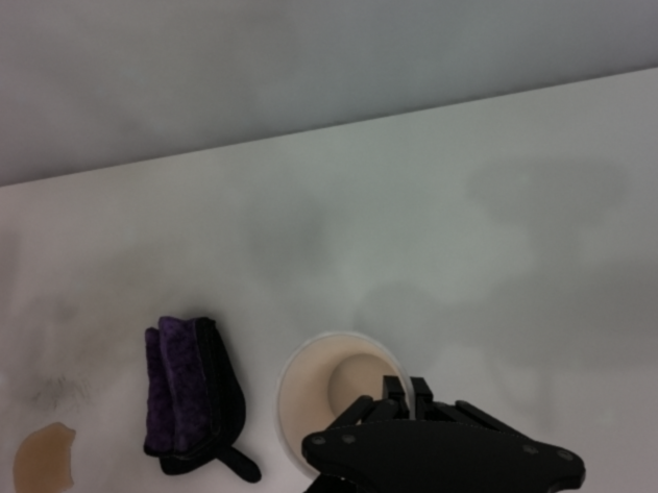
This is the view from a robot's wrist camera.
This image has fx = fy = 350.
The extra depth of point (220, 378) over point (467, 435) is 0.17 m.
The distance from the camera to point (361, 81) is 0.33 m.
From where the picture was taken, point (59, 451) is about 0.33 m away.
